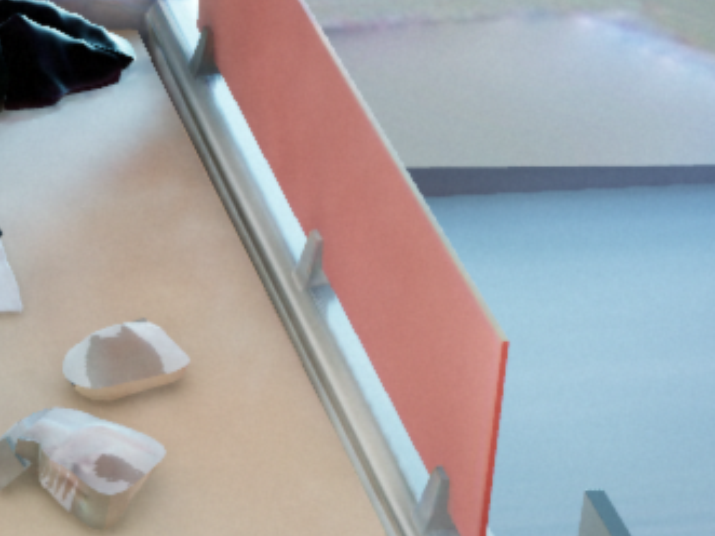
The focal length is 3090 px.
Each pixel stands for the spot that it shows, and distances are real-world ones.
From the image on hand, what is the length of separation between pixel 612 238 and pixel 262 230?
1853 millimetres

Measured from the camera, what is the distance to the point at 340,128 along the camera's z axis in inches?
162.85

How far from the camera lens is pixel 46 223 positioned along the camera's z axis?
14.708 ft

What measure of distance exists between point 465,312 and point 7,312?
852 millimetres

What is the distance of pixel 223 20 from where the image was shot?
15.585 feet

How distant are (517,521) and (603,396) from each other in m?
0.470

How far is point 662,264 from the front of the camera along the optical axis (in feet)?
20.027

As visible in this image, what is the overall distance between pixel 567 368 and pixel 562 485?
1.316ft

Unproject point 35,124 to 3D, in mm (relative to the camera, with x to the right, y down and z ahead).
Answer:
(-497, -222, 4761)

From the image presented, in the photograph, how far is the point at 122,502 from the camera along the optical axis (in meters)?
3.792

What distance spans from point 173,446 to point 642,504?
1543mm

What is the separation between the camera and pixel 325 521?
3.863 m

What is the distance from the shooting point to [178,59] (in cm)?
492.1

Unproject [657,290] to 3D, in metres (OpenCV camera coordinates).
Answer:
(0.580, 0.044, 6.010)

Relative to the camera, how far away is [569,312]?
5.905 meters

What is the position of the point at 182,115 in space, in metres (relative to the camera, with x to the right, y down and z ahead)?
(-0.277, -0.242, 4.895)

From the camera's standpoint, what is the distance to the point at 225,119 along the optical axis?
15.445 ft
